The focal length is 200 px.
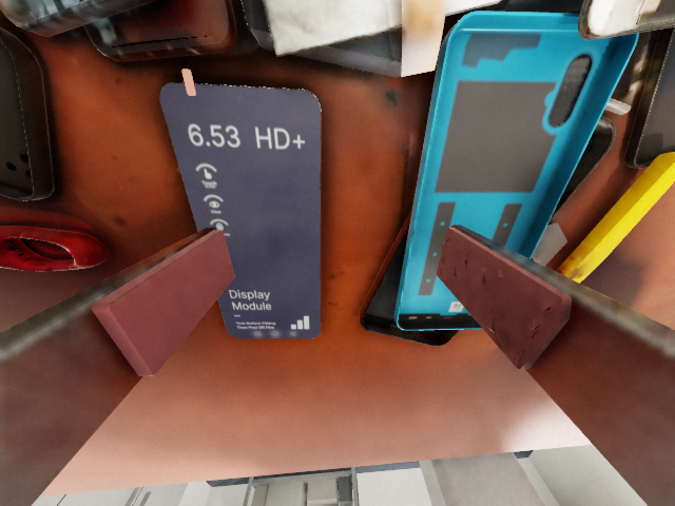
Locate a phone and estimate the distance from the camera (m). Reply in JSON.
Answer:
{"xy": [218, 135], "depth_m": 0.098}

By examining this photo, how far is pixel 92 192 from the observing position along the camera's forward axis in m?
0.115

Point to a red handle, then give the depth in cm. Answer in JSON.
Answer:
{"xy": [81, 251], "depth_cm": 11.5}

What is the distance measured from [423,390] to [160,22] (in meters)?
0.322

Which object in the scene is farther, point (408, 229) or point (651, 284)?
point (651, 284)

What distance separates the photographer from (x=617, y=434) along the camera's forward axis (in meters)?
0.032

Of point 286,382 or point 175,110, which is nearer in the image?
point 175,110

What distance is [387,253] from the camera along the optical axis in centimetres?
14.0

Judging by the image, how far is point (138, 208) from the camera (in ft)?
0.395

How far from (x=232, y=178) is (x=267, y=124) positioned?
0.109ft

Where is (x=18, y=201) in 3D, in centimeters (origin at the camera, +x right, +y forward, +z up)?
(-18.7, 11.6, 3.0)

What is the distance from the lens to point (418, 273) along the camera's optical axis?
13.3 cm

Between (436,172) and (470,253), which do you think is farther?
(436,172)

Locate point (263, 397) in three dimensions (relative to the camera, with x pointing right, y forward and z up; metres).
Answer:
(-0.079, 0.212, -0.155)

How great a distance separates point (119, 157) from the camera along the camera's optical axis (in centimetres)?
10.8

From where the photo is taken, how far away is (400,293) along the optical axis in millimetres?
134

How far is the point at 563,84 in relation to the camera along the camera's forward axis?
0.297ft

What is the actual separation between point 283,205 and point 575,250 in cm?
20.0

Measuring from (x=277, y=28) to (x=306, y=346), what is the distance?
19.8cm
